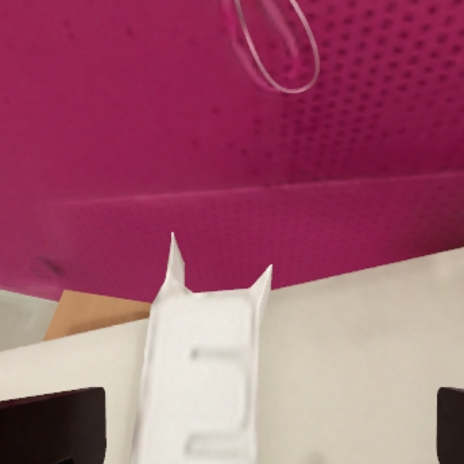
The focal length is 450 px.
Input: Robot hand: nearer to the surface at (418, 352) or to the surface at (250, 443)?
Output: surface at (250, 443)
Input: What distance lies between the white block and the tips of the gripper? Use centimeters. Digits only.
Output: 4.4
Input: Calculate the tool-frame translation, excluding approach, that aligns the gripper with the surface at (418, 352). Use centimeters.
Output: right 5.1, down 1.2
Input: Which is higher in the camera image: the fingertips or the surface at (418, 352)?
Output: the surface at (418, 352)
